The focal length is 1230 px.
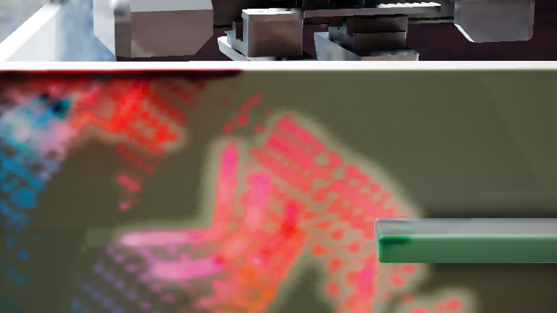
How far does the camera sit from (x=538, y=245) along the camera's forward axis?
1.392ft

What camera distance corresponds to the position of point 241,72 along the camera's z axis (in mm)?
430

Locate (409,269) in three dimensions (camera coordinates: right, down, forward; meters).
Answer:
(0.048, 0.041, 0.450)

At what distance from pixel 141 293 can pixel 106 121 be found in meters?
0.07

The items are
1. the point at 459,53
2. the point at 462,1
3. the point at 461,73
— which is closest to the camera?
the point at 461,73

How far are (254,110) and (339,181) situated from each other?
40 millimetres

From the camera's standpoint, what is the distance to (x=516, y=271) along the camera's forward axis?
1.477ft

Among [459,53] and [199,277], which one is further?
[459,53]

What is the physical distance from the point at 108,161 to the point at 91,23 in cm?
30.7

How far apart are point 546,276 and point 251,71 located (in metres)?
0.13

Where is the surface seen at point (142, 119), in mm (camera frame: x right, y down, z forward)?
(-48, -13, 434)

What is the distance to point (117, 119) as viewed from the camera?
0.43m

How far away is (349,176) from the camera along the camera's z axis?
0.44 metres

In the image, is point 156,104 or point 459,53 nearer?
point 156,104

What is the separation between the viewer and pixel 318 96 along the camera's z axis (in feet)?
1.42

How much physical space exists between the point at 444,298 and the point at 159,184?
11.3cm

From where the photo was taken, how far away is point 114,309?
1.490 feet

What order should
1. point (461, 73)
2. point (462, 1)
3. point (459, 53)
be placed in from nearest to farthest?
point (461, 73) < point (462, 1) < point (459, 53)

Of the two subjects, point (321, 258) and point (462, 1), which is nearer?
point (321, 258)

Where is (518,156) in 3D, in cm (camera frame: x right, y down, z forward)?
(8.6, 0.0, 43.8)

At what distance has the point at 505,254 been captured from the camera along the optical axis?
42.5cm

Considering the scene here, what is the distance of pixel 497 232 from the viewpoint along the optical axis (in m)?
0.43
